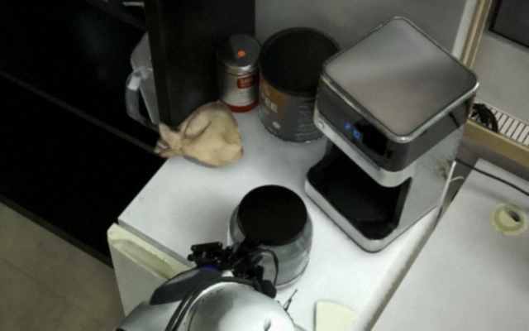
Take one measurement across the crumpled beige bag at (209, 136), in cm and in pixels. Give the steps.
Actual size ≈ 16.3 cm
Edge pixels: (160, 155), (238, 126)
Size in pixels = √((238 - 160)² + (155 - 126)²) = 83 px
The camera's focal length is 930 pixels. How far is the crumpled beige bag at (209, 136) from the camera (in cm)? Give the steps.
Distance = focal length × actual size / size in pixels = 930 × 16.3 / 83 = 182.6 cm
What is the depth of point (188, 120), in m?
1.828
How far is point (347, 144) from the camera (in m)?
1.547
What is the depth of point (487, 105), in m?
1.908
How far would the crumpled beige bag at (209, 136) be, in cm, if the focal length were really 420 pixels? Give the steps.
Distance = focal length × actual size / size in pixels = 420 × 16.3 / 83 = 82.5 cm
